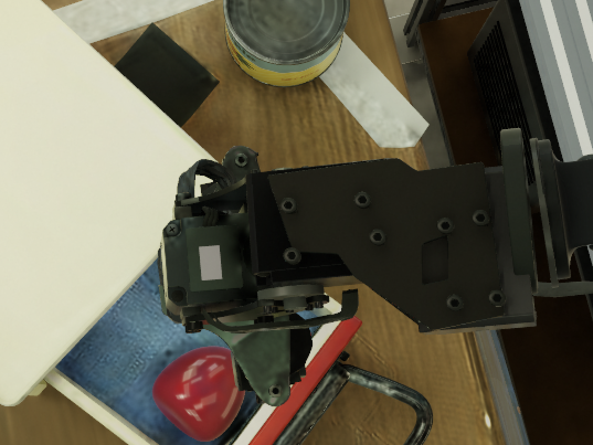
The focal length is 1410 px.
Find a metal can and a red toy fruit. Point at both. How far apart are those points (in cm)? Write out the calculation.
Metal can: at (304, 21), depth ≈ 72.2 cm
Red toy fruit: at (197, 409), depth ≈ 66.6 cm
Gap in the image plane ≈ 19.8 cm
Depth gap = 72.2 - 66.6 = 5.6 cm
Total distance = √(gap in the image plane² + depth gap²) = √(19.8² + 5.6²) = 20.6 cm
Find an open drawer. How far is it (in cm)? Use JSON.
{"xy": [315, 393], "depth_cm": 69.5}
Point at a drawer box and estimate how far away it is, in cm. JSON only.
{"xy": [20, 187], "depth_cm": 65.3}
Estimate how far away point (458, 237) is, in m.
0.409
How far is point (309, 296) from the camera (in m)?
0.434
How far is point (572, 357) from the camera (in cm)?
125.1
